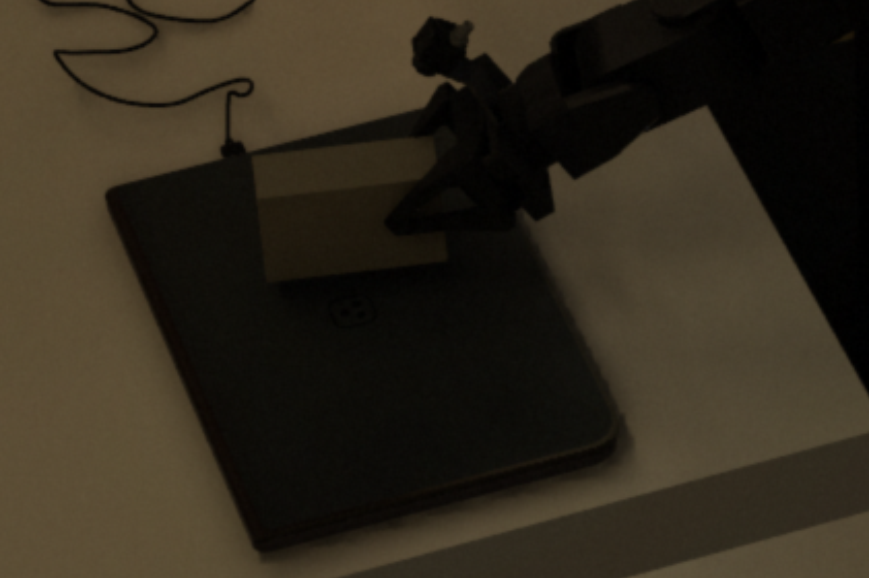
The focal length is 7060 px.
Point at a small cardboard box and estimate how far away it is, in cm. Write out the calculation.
Pixel: (318, 193)
Edges: (342, 144), (357, 272)
Apparent size = √((357 − 342)² + (272 − 144)²) = 129 px
Physical size ≈ 8.3 cm
Depth = focal length × physical size / apparent size = 7060 × 8.3 / 129 = 454.2 cm
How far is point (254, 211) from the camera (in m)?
4.582
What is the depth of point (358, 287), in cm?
451.8
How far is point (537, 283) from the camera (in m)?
4.509
